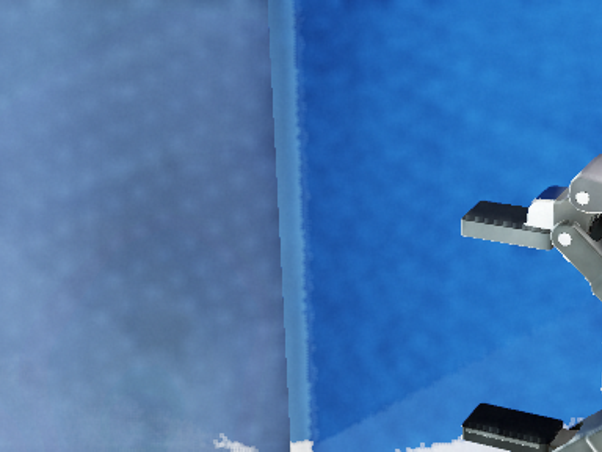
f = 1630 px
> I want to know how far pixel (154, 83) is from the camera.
Estimated at 93.3 cm.
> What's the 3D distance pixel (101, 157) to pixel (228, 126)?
They're about 8.9 cm apart.
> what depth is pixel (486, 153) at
About 79.4 cm.
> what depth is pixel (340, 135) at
Depth: 93.9 cm.
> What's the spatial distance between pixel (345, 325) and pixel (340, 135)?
That's roughly 12.2 cm.
